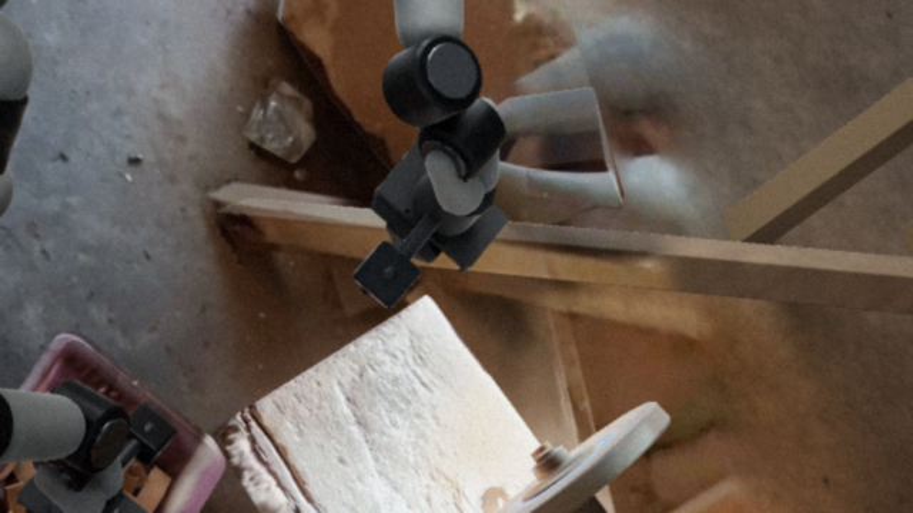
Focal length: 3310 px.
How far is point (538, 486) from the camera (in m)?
2.638
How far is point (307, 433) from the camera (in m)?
2.745
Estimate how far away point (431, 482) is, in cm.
279.6
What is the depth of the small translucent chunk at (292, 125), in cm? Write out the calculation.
Real size ≈ 6.7 cm
Edge pixels: (262, 108), (315, 138)
Apparent size = √((315 - 262)² + (138 - 108)²) = 61 px
Depth = focal length × real size / apparent size = 3310 × 6.7 / 61 = 363.6 cm
